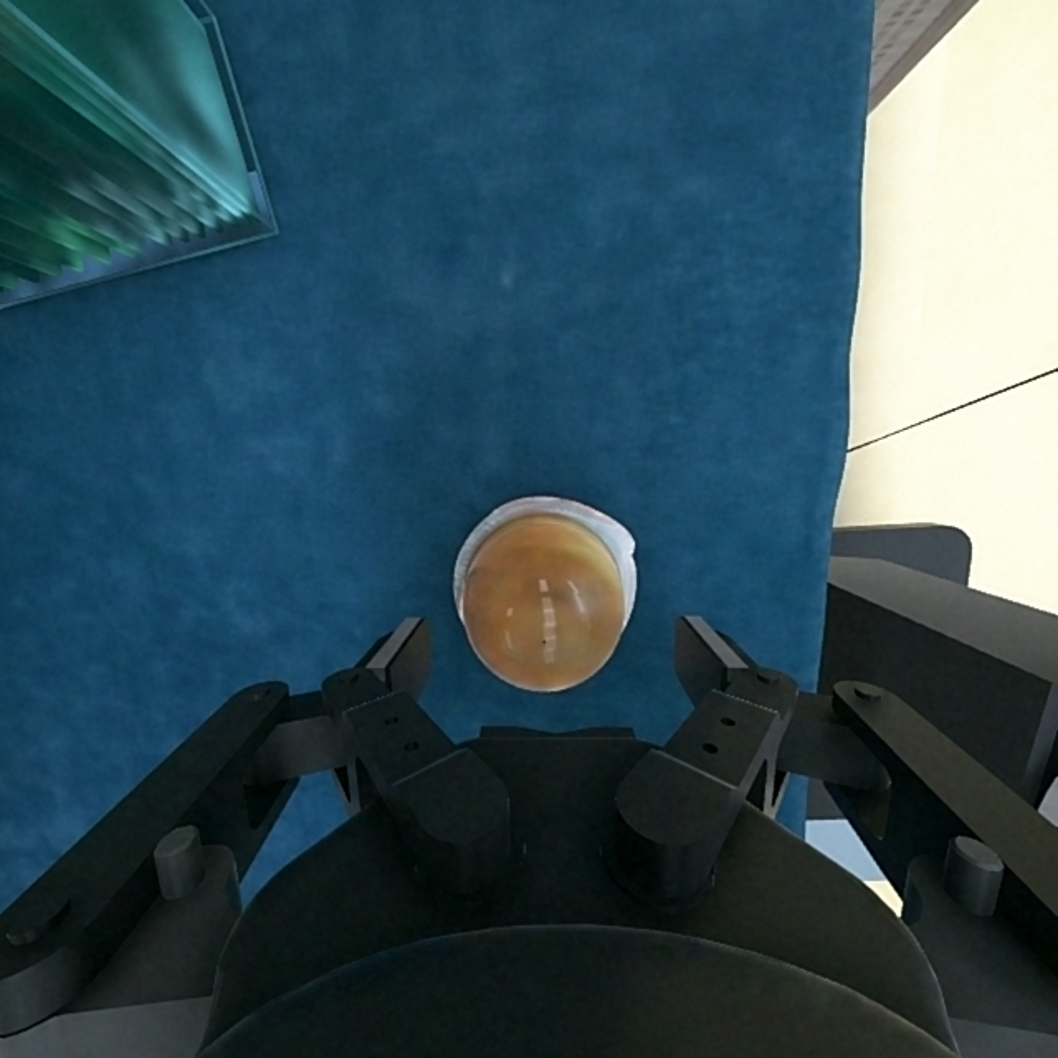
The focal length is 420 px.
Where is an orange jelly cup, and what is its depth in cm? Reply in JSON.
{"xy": [552, 557], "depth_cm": 15.7}
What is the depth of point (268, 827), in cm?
8.8
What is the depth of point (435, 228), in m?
0.180
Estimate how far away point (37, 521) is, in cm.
20.8
